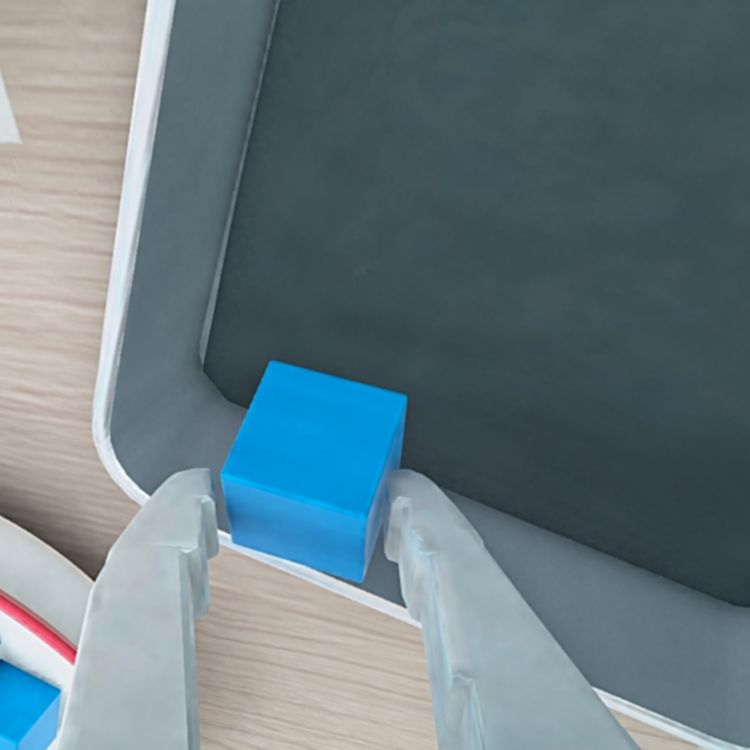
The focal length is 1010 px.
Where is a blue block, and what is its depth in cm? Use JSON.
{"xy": [295, 492], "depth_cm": 13.0}
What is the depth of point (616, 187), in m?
0.140
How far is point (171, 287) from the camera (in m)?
0.161
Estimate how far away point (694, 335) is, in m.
0.150
